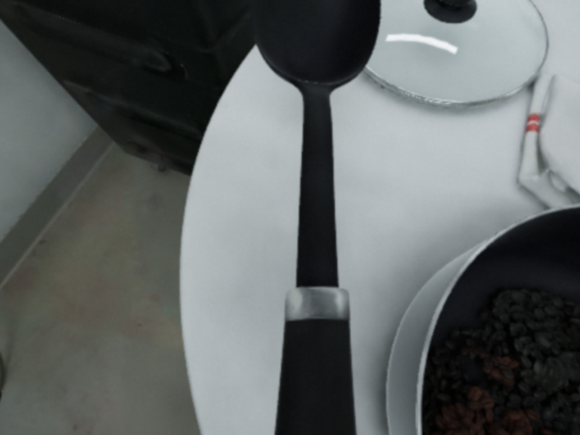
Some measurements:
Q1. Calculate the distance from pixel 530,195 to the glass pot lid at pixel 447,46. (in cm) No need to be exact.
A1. 18 cm

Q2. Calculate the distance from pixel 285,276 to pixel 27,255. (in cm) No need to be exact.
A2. 119 cm

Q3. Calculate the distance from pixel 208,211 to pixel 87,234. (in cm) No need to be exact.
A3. 101 cm

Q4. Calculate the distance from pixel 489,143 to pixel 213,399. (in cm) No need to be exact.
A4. 35 cm

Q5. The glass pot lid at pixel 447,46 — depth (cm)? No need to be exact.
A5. 32 cm

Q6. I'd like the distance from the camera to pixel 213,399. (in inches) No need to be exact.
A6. 10 in

